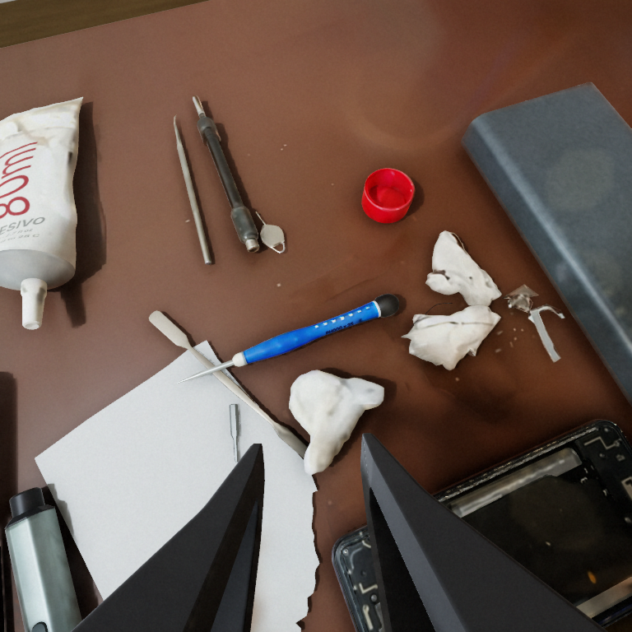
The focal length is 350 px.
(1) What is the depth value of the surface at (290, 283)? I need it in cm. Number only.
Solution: 21
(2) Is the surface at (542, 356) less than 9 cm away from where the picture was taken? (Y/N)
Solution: N.
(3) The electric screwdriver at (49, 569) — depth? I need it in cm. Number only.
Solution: 15
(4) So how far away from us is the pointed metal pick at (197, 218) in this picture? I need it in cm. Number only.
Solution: 22
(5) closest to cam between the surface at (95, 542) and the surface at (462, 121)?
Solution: surface at (95, 542)
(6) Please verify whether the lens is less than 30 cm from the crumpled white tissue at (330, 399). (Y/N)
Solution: Y.
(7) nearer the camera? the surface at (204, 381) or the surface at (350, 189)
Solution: surface at (204, 381)
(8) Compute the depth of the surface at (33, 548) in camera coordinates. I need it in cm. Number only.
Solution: 15
